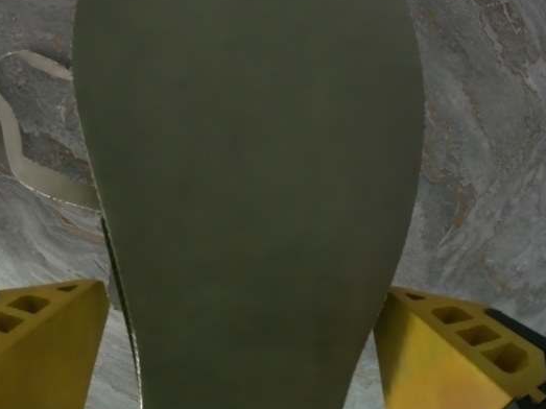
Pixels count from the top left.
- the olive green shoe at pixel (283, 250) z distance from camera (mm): 80
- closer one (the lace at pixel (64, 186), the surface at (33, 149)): lace at pixel (64, 186)
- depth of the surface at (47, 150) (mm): 138
